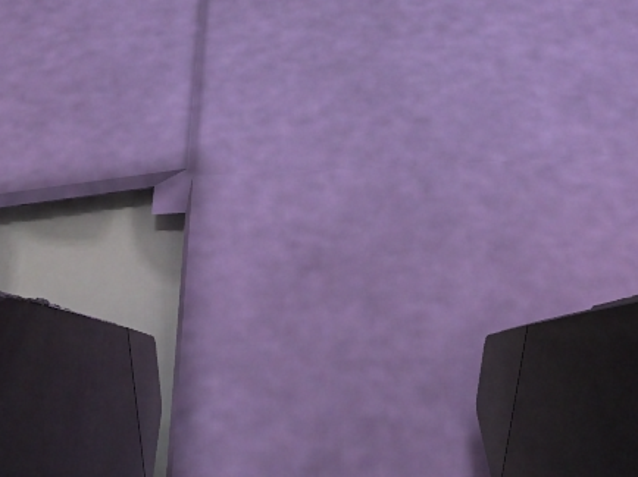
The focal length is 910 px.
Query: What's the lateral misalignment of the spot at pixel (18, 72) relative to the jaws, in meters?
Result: It's 0.052 meters to the left.
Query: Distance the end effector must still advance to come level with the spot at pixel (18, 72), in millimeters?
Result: 68 millimeters more.
